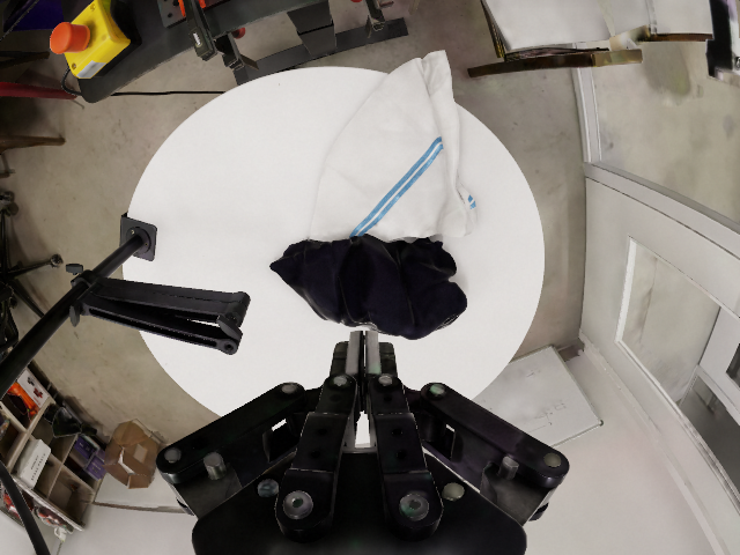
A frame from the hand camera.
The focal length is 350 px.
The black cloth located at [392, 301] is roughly 15.8 centimetres across.
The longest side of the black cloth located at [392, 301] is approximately 31.1 centimetres.
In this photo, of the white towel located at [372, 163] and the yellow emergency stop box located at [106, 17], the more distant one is the white towel.
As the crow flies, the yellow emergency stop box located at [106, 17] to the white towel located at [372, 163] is 43.4 centimetres.
